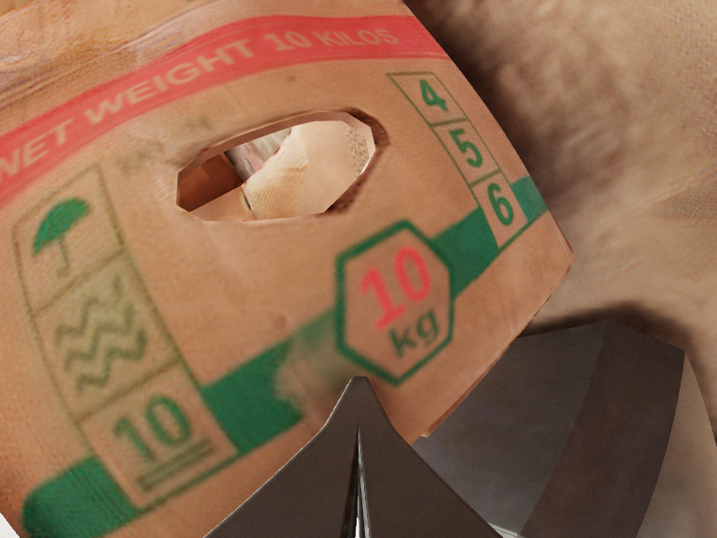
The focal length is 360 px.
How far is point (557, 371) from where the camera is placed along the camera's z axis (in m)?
0.291

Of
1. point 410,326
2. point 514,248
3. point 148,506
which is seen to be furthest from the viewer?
point 514,248

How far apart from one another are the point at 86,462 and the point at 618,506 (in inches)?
12.00

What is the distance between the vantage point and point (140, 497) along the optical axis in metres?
0.072

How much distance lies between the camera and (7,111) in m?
0.088

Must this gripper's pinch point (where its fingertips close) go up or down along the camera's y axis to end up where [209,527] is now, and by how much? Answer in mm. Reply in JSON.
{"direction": "down", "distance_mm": 37}

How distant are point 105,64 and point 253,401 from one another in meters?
0.149

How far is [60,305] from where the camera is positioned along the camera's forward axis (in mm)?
75

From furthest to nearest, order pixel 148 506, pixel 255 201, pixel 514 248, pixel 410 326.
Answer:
pixel 255 201, pixel 514 248, pixel 410 326, pixel 148 506

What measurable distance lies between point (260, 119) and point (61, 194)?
7.0cm

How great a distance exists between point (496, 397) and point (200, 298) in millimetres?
334

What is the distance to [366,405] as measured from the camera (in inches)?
3.26

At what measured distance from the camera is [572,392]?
255mm

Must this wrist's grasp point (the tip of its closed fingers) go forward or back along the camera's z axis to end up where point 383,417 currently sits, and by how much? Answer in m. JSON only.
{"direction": "back", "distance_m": 0.031}

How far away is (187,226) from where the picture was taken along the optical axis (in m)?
0.090

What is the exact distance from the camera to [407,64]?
16.0 centimetres

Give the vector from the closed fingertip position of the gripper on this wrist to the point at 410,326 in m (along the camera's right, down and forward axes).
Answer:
(0.016, -0.019, 0.005)

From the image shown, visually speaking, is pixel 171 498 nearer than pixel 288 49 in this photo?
Yes

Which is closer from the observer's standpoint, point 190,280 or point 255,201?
point 190,280

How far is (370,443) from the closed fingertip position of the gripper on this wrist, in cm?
4.3

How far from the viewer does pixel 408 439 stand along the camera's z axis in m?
0.117

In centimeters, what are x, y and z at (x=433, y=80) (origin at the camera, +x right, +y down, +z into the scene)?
(3.8, -9.6, 16.4)

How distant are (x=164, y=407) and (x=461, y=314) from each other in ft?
0.336

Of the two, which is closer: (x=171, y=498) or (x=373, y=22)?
(x=171, y=498)

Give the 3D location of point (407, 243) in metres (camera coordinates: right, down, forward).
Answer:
(0.016, -0.008, 0.114)

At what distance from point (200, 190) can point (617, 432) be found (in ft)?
2.115

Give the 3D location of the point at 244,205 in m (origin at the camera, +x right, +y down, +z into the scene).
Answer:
(-0.180, -0.099, 0.543)
